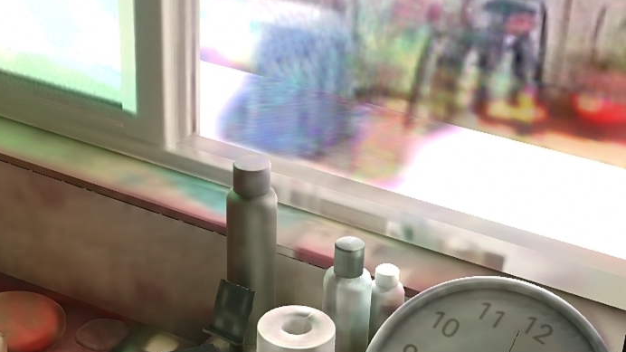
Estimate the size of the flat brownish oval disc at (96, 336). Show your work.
True size ≈ 8.0 cm
Edges: (80, 344), (124, 323)
Size in pixels = √((124 - 80)² + (344 - 323)²) = 49 px
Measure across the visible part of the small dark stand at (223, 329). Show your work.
True size ≈ 6.3 cm
Edges: (202, 329), (246, 330)
Size in pixels = √((246 - 202)² + (330 - 329)²) = 44 px
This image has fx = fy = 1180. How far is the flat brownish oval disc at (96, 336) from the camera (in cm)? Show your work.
Depth = focal length · true size / size in pixels = 1180 · 8.0 / 49 = 192.7 cm
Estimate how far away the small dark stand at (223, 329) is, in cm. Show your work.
Depth = focal length · true size / size in pixels = 1180 · 6.3 / 44 = 169.0 cm
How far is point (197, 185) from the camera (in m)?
1.850
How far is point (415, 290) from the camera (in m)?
1.592
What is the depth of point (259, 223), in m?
1.580
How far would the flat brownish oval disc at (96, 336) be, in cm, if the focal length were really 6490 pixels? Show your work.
Depth = focal length · true size / size in pixels = 6490 · 8.0 / 49 = 1059.6 cm
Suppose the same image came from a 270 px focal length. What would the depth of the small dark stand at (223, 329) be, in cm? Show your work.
Depth = focal length · true size / size in pixels = 270 · 6.3 / 44 = 38.7 cm
